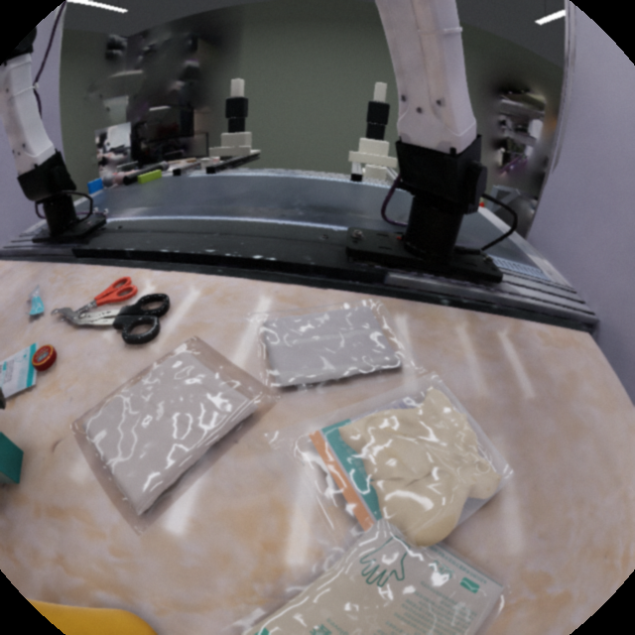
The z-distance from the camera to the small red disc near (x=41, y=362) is 5.8 inches.
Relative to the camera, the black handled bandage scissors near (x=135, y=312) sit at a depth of 8.2 inches.
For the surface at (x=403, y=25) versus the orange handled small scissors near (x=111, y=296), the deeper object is the orange handled small scissors near (x=111, y=296).
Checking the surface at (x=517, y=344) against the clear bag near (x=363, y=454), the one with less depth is the clear bag near (x=363, y=454).
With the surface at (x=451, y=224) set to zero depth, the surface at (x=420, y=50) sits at -5.5 inches.
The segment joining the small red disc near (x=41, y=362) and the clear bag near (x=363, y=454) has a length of 9.9 inches.
